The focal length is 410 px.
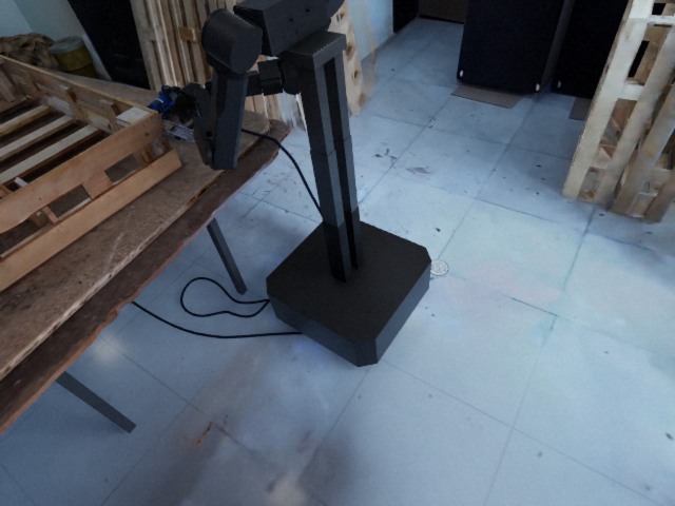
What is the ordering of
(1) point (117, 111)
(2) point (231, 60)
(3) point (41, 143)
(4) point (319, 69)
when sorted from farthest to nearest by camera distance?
(3) point (41, 143) > (1) point (117, 111) > (4) point (319, 69) > (2) point (231, 60)

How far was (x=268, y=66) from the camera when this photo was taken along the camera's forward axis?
1.544 m

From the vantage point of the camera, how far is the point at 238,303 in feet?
7.066

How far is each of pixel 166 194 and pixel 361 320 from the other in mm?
897

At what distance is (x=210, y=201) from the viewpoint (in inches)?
56.59

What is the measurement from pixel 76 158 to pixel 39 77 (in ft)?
2.956

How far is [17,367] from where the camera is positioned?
1.064 metres

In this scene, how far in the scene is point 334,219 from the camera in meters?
1.569

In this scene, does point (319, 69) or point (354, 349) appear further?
point (354, 349)

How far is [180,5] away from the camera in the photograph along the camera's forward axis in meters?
2.885

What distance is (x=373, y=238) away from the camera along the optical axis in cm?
201.7

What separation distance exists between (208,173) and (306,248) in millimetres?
663

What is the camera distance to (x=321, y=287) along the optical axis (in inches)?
72.87

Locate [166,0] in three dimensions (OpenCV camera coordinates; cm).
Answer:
(-117.1, -172.6, 280.2)

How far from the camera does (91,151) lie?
49.78 inches

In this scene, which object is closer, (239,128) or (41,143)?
(239,128)

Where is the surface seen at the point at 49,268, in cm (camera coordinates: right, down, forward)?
(-88.8, 4.7, 126.2)

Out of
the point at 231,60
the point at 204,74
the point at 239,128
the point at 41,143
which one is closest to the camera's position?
the point at 231,60

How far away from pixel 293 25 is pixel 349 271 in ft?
3.313

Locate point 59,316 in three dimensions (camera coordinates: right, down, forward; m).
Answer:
(-0.765, 0.176, 1.129)

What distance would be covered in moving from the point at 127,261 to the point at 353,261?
94.4cm

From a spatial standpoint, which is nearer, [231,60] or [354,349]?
[231,60]

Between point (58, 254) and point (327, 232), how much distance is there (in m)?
0.920
